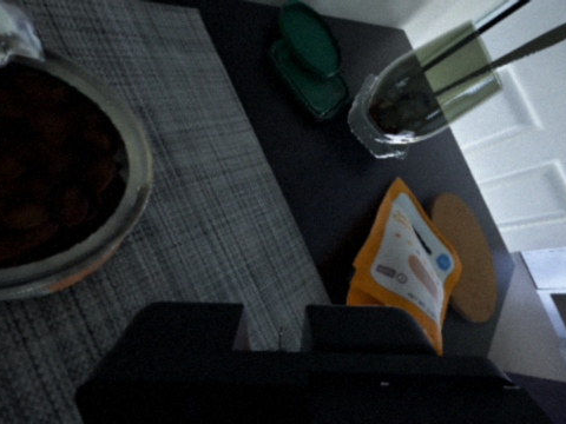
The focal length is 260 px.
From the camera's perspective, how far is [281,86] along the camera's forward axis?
257 mm

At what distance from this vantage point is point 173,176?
6.68 inches

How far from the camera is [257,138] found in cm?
22.2

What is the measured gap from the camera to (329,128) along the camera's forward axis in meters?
0.285

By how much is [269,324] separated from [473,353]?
30.9 cm

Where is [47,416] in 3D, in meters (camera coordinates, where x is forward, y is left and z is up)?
(0.110, 0.101, -0.087)

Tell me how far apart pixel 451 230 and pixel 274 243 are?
11.48 inches

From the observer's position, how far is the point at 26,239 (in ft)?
0.321

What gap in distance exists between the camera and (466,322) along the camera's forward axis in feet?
1.144

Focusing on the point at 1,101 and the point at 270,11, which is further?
the point at 270,11

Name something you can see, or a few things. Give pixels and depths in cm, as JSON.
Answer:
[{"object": "almond", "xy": [5, 165], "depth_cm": 9.3}, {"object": "clear glass", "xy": [430, 72], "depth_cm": 23.6}, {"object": "round green lid", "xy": [304, 34], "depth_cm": 28.4}]

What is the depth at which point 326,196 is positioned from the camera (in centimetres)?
25.4

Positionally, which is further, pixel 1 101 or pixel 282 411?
pixel 1 101

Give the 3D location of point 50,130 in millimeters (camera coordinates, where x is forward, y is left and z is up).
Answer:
(97, 88, 31)

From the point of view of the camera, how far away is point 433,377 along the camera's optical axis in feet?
0.119

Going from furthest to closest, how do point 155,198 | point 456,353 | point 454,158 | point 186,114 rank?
1. point 454,158
2. point 456,353
3. point 186,114
4. point 155,198

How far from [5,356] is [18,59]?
11.7 centimetres
